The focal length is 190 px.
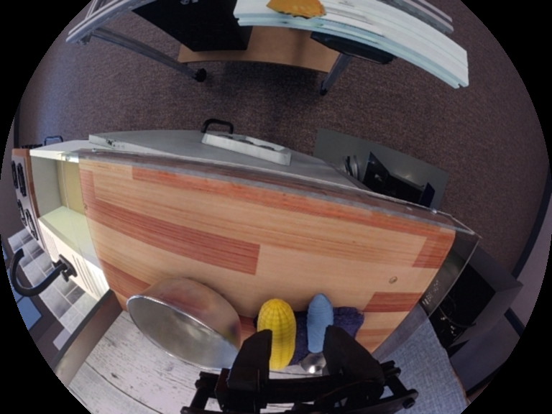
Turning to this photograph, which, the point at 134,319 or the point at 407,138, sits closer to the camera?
the point at 134,319

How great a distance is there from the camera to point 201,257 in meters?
0.144

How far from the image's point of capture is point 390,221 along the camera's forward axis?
0.389ft

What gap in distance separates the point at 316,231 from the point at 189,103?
688mm

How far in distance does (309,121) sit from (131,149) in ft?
1.810

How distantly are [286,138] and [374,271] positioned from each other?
0.541 metres

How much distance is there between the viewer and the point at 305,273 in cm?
13.9

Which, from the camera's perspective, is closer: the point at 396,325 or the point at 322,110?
the point at 396,325

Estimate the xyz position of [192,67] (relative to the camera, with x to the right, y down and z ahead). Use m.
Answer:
(-0.305, -0.514, 0.524)

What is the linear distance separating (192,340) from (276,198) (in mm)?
196

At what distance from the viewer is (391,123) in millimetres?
539

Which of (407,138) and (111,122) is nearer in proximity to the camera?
(407,138)

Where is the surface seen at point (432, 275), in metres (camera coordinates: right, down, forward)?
(0.151, 0.066, 0.133)

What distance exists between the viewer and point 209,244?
0.138 m

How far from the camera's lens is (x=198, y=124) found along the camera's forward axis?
1.974 feet

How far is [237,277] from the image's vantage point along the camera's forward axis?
14.7 cm

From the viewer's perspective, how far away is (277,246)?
0.436 feet

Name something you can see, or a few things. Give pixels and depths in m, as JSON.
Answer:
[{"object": "spoon", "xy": [315, 320], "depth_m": 0.136}, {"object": "silver metal pot", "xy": [203, 319], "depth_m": 0.113}]
